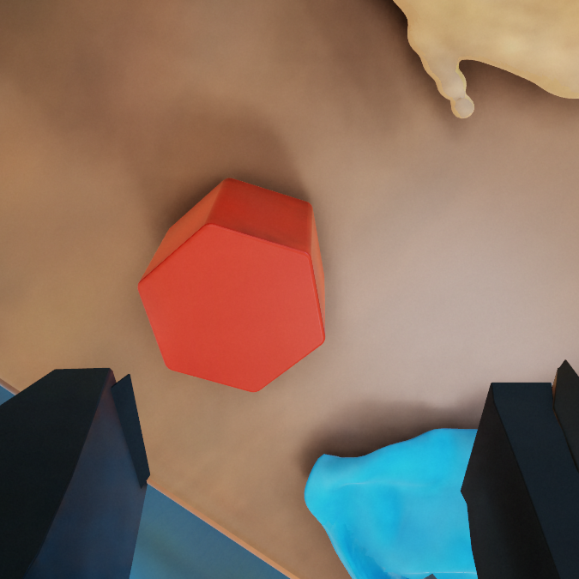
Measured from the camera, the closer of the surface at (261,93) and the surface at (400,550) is the surface at (261,93).
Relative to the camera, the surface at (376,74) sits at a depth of 0.124 metres.
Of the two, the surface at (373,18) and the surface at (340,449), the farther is the surface at (340,449).
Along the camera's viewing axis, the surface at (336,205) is 0.136 metres out.
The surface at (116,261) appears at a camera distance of 0.143 metres.
